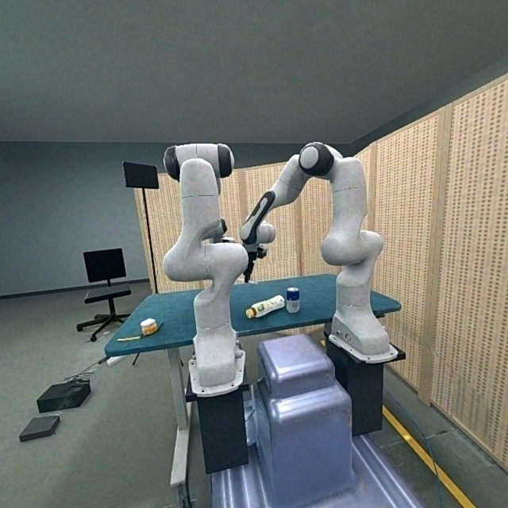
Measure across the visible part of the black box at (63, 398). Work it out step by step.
True span ≈ 19.7 cm
Edges: (61, 383), (65, 409)
Apparent span = √((65 - 61)² + (409 - 383)²) = 26 px
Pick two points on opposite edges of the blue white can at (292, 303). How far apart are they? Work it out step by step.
True span ≈ 12.7 cm
Edges: (292, 287), (292, 313)
Apparent span = 313 - 287 = 26 px
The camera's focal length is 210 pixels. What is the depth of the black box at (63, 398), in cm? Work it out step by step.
Depth = focal length · true span / apparent span = 210 · 19.7 / 26 = 159.1 cm
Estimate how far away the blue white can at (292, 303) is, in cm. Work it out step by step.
Depth = focal length · true span / apparent span = 210 · 12.7 / 26 = 102.6 cm
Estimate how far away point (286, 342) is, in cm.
75.5
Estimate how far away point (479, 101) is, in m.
0.950
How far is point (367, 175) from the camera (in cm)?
167.3
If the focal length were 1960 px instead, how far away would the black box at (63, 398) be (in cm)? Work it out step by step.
Depth = focal length · true span / apparent span = 1960 · 19.7 / 26 = 1485.1 cm
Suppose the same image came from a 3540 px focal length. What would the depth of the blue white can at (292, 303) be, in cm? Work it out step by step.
Depth = focal length · true span / apparent span = 3540 · 12.7 / 26 = 1729.2 cm
